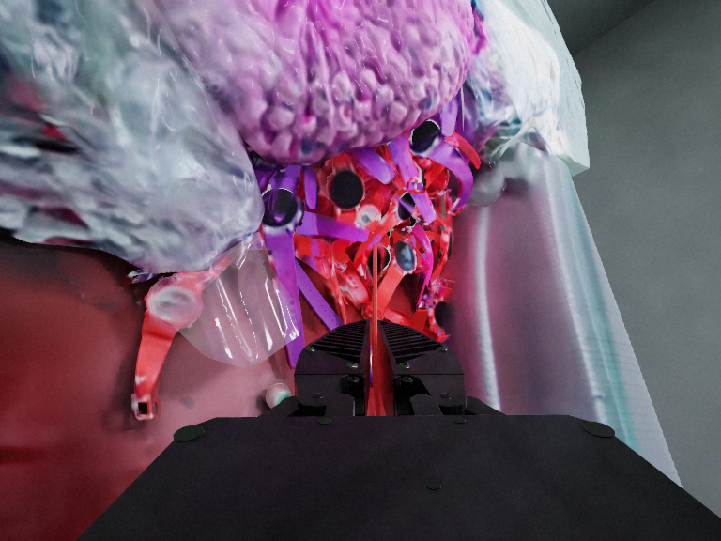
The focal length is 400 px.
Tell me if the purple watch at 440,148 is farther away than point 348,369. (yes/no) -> Yes
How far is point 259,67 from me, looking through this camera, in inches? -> 9.4
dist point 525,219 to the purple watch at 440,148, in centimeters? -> 12.4
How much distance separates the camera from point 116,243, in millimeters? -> 250
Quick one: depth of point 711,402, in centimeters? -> 147.4
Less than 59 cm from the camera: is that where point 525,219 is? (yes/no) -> Yes
